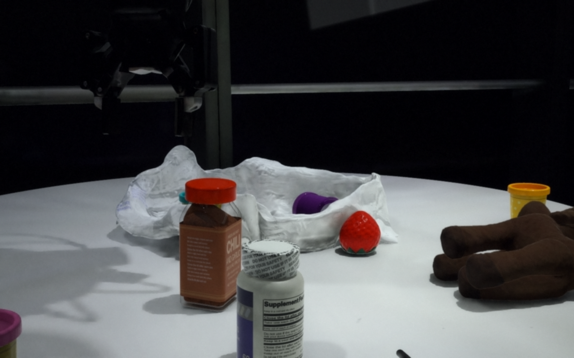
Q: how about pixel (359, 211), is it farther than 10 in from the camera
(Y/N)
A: Y
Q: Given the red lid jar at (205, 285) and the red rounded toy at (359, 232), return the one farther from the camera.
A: the red rounded toy
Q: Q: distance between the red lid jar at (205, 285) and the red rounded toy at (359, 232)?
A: approx. 8.6 in
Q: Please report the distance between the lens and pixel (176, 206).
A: approx. 27.8 in
